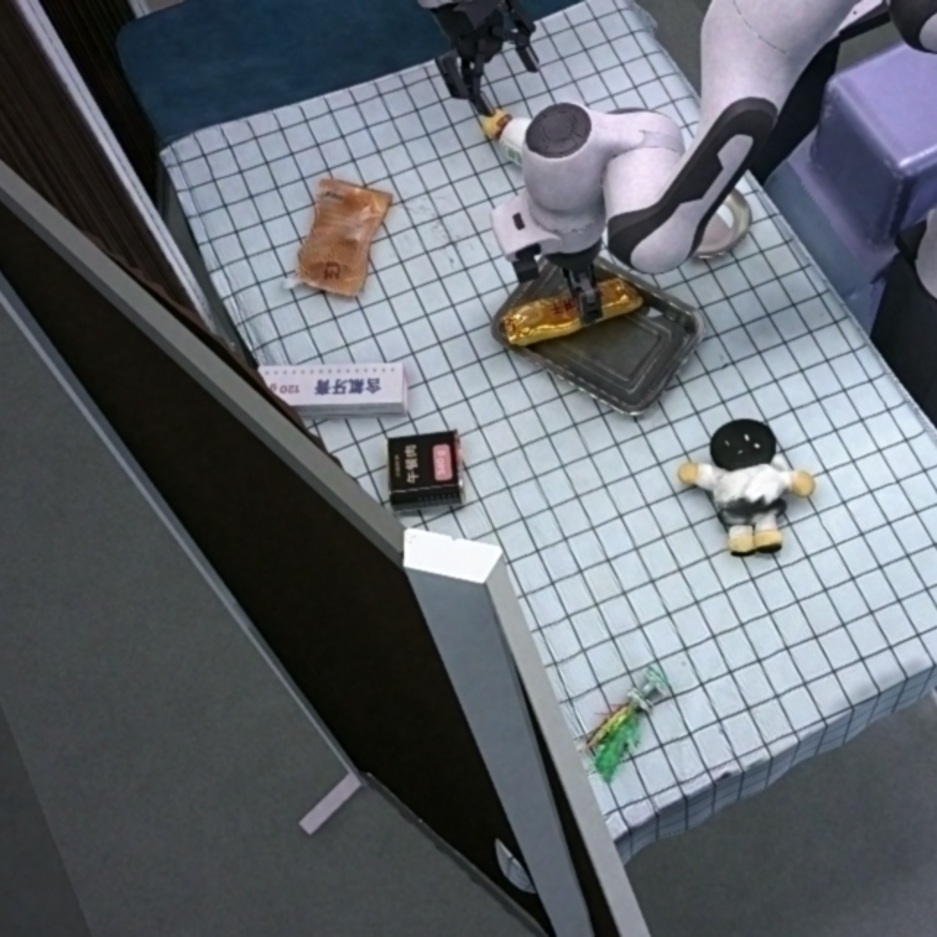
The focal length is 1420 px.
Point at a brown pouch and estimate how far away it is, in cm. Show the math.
Location: (337, 271)
Endpoints: (311, 226), (370, 245)
Size in the image = sqrt((370 - 311)^2 + (245 - 226)^2) = 62 px
True size ≈ 8.7 cm
Depth = focal length * true size / size in the image = 1420 * 8.7 / 62 = 199.3 cm
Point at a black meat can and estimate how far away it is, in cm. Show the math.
Location: (434, 457)
Endpoints: (420, 433), (428, 507)
Size in the image = sqrt((428 - 420)^2 + (507 - 433)^2) = 74 px
True size ≈ 9.3 cm
Depth = focal length * true size / size in the image = 1420 * 9.3 / 74 = 178.5 cm
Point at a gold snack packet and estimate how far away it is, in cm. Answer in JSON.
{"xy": [554, 322], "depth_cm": 179.6}
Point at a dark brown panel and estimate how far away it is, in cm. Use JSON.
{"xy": [37, 110], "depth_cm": 128.3}
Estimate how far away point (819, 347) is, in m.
1.830
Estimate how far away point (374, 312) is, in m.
1.855
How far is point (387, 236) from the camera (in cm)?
190.7
